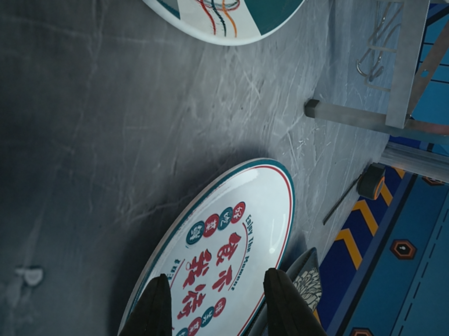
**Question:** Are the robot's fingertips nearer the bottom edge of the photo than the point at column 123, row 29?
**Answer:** yes

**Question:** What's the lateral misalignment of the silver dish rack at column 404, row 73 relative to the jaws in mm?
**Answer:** 128 to the right

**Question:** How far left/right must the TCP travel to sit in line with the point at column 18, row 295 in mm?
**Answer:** 87 to the left

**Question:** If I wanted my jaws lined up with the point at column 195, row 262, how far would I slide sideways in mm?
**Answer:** 15 to the left

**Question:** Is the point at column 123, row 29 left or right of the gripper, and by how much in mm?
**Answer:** 38 to the left

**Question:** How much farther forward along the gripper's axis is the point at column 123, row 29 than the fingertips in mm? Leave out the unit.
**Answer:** 89

